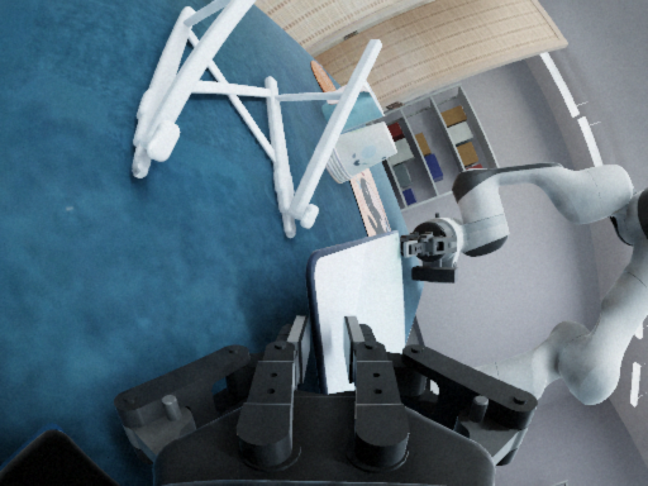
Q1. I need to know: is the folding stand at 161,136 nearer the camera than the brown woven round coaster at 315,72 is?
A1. yes

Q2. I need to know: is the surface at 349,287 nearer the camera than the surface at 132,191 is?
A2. no

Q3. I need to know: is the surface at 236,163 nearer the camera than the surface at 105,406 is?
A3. no

